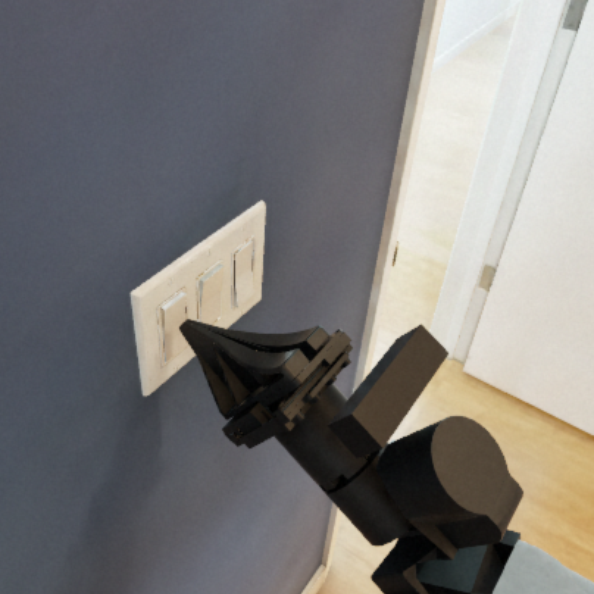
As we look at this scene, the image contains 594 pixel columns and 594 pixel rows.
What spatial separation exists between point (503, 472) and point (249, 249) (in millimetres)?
267

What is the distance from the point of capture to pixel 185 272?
1.592ft

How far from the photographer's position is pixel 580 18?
1.399 m

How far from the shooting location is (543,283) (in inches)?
68.51

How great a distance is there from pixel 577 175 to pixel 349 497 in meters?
1.324

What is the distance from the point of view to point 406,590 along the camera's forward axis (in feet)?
1.414

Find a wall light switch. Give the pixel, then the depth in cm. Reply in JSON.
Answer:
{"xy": [152, 365], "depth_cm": 50.1}

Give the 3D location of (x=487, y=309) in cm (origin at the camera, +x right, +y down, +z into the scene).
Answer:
(53.1, 3.2, 188.4)

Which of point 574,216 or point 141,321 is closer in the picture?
point 141,321

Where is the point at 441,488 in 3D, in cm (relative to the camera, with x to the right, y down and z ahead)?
(7.9, 10.8, 37.5)

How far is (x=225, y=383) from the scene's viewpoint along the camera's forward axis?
1.597ft

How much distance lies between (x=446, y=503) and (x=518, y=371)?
1.659 meters

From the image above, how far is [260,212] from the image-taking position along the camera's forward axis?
54.6 cm

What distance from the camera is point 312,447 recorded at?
434 mm

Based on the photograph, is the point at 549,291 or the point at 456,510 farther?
the point at 549,291

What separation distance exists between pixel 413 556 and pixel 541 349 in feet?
5.038

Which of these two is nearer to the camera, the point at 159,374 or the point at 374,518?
the point at 374,518

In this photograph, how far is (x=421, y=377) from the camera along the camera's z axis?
0.395 metres
